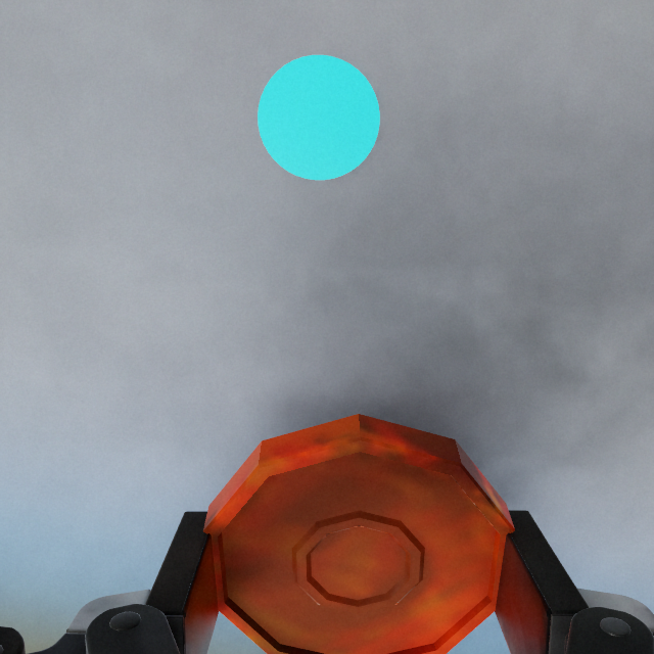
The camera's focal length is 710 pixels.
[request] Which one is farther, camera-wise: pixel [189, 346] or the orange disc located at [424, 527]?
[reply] pixel [189, 346]
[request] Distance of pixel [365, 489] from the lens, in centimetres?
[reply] about 13.5 centimetres
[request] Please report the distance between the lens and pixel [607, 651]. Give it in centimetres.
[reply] about 9.8 centimetres
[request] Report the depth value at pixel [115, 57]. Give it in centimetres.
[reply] about 13.2 centimetres
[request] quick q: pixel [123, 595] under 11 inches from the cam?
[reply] yes
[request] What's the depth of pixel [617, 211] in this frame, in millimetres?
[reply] about 143 millimetres
